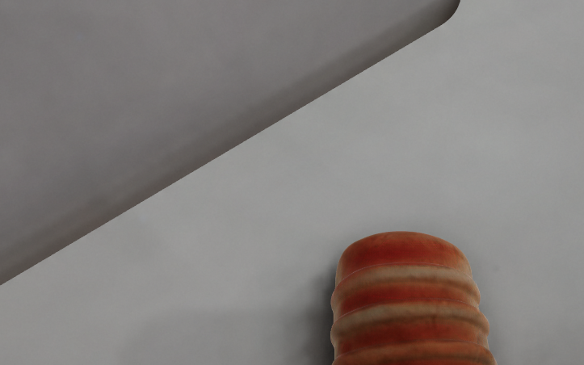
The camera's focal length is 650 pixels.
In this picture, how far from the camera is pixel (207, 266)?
12.1 in
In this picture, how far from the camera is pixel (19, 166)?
11.7 in
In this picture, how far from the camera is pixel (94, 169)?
12.9 in
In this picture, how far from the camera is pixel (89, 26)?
10.6 in
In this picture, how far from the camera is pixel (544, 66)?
15.0 in
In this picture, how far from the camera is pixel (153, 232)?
12.5 in
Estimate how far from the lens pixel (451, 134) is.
13.8 in
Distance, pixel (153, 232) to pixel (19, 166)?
2.7 in
